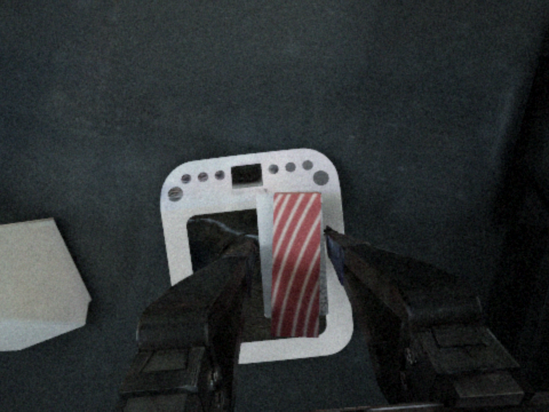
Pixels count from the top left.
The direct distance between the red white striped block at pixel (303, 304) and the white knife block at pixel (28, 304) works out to 221 mm.
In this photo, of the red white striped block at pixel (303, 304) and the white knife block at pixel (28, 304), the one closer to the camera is the red white striped block.
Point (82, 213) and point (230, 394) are 248 mm apart.
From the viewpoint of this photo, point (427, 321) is 70 mm away.
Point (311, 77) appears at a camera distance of 242 mm.
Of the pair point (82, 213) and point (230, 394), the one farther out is point (82, 213).
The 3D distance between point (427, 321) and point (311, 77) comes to 231 mm.
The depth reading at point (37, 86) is 249 mm.
